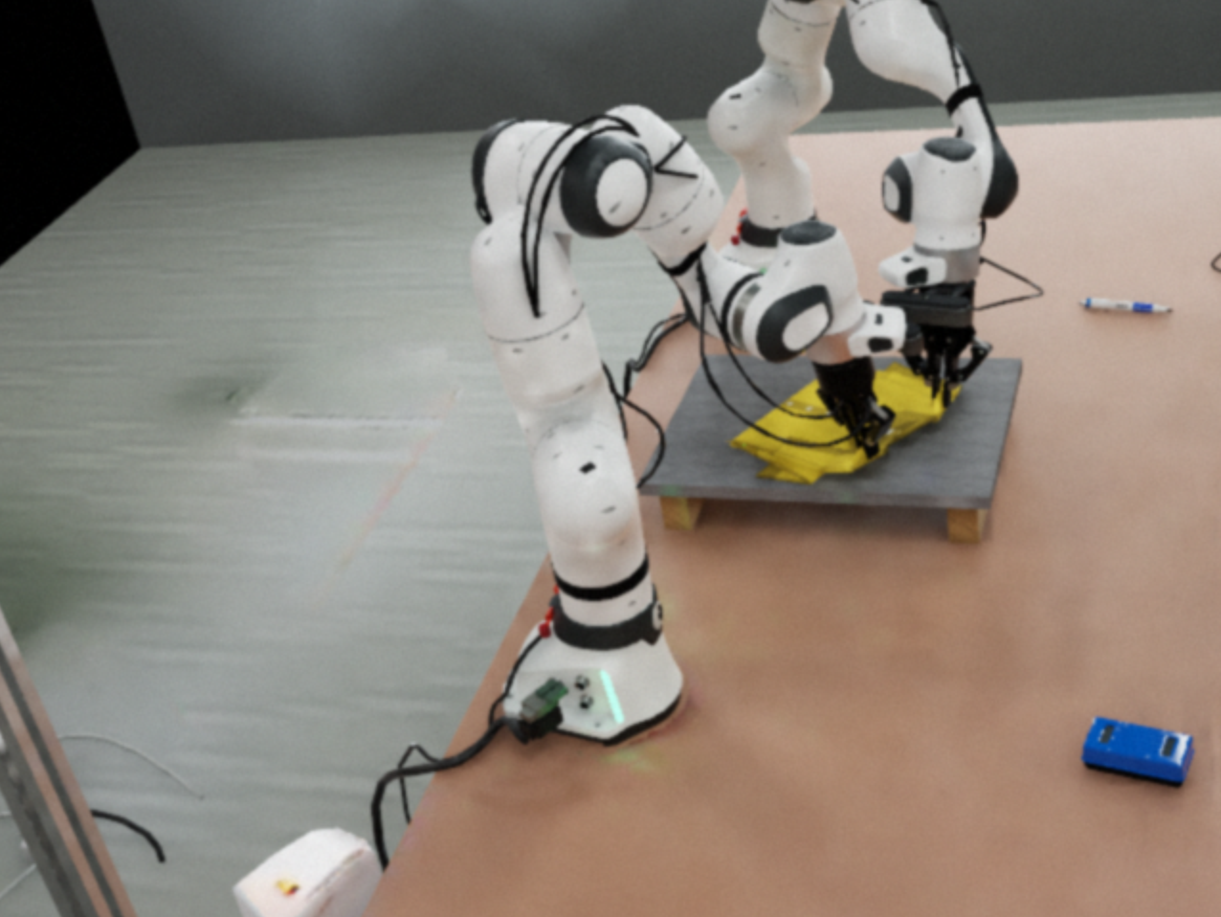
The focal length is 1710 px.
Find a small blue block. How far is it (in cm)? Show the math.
Location: (1160, 760)
Endpoints: (1085, 741), (1190, 762)
Size in pixels = sqrt((1190 - 1085)^2 + (762 - 741)^2) = 107 px
Real size ≈ 11.1 cm
Depth = focal length * real size / size in pixels = 1710 * 11.1 / 107 = 177.4 cm
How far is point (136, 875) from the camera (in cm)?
308.0
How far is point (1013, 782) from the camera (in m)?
1.901
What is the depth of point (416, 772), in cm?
207.6
